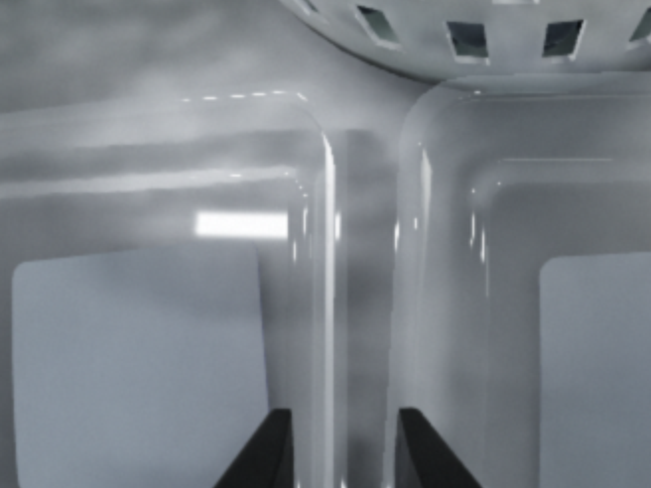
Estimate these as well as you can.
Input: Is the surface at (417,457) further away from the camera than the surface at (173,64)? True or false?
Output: false
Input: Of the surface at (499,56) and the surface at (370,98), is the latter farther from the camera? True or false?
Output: true
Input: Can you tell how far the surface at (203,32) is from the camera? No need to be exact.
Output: The depth is 16 cm.
